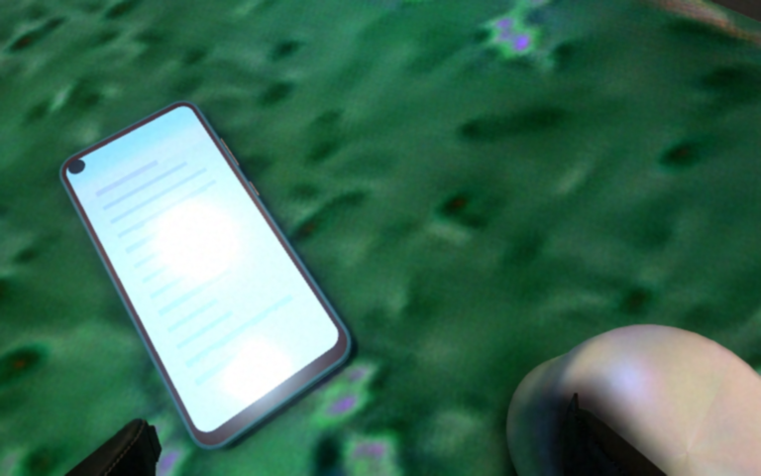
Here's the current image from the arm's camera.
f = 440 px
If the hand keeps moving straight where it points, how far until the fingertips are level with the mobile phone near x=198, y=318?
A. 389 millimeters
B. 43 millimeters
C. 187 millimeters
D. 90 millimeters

D

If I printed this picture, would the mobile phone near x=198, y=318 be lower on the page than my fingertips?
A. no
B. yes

A

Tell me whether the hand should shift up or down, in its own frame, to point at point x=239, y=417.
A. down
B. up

A

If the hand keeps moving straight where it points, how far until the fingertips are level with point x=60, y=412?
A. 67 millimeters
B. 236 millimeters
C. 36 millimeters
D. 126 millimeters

A

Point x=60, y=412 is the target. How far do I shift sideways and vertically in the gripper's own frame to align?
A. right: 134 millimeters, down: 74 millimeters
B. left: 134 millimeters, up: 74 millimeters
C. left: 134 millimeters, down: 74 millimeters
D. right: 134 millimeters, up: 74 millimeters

C

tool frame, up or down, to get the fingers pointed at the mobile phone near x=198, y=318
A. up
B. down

B

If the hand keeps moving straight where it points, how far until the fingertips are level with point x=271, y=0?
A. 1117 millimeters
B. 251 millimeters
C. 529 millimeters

B

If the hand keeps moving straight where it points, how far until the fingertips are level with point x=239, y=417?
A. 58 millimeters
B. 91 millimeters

A

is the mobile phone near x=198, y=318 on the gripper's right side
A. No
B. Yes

A

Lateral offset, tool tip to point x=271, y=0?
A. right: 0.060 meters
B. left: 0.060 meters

B

